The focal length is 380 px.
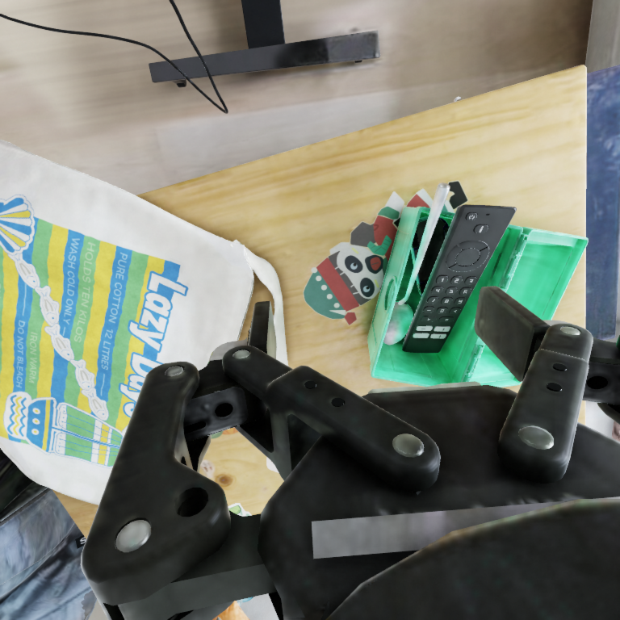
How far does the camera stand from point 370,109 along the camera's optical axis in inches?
44.86

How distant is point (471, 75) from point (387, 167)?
105.8cm

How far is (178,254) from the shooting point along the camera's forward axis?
333 mm

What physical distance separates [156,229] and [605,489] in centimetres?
33.0

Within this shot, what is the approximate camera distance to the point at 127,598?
0.201 feet

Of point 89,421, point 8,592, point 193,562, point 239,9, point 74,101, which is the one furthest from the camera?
point 74,101

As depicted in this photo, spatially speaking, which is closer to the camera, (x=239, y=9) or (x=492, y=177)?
(x=492, y=177)

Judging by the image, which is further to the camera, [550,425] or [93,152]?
[93,152]

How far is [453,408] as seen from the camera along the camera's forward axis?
3.56 inches

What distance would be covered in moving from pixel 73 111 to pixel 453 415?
1.44 metres

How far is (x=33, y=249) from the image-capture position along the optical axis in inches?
12.87

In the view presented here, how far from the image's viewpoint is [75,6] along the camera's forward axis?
1.05m

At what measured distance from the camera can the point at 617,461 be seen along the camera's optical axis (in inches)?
2.95

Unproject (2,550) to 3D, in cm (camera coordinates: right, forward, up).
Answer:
(-39.9, 49.2, -31.1)

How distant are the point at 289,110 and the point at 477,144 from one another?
0.98m

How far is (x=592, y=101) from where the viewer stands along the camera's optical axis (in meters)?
0.75

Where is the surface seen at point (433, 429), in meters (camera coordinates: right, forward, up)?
(0.027, 0.084, -0.027)
